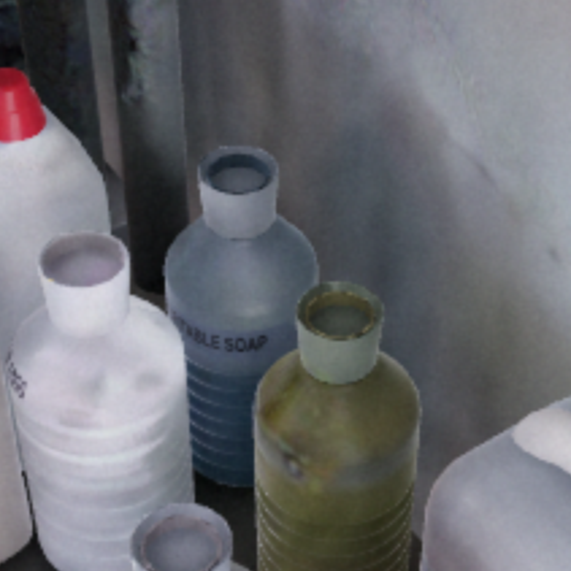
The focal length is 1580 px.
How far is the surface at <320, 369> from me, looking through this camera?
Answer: Depth: 76.4 cm.
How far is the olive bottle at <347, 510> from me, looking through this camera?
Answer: Depth: 79.7 cm.
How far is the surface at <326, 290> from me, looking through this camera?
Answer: Depth: 77.8 cm.
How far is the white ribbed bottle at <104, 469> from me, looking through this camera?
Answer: Depth: 82.6 cm.
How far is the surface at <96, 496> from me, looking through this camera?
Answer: Depth: 84.2 cm.
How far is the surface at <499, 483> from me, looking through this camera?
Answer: Depth: 60.6 cm.
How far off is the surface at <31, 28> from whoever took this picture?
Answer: The depth is 103.0 cm.
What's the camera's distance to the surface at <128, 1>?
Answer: Close to 92.8 cm.
